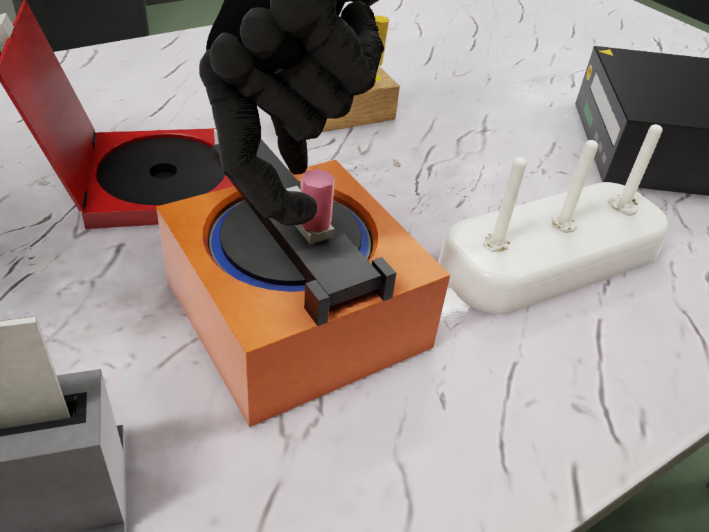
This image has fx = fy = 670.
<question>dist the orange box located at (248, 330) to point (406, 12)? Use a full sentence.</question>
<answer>From the orange box located at (248, 330) to point (406, 12) it is 771 millimeters.</answer>
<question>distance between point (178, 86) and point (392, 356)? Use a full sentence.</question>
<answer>distance from point (178, 86) to point (392, 356) is roughly 483 millimeters</answer>
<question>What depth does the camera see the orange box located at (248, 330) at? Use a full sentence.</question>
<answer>The orange box located at (248, 330) is at a depth of 418 millimeters.</answer>
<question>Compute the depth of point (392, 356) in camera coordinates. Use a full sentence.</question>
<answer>From the viewpoint of this photo, point (392, 356) is 497 millimeters away.</answer>
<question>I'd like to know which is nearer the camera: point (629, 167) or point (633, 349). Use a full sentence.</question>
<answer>Between point (629, 167) and point (633, 349), the one more in the foreground is point (633, 349).</answer>
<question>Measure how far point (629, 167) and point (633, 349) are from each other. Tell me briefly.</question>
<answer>Straight-line distance, point (629, 167) to point (633, 349): 240 millimeters.</answer>
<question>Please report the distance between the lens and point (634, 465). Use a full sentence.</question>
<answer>The camera depth at point (634, 465) is 458 millimeters.</answer>
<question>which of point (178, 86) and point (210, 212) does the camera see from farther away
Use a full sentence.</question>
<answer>In terms of distance to the camera, between point (178, 86) and point (210, 212) the larger belongs to point (178, 86).</answer>
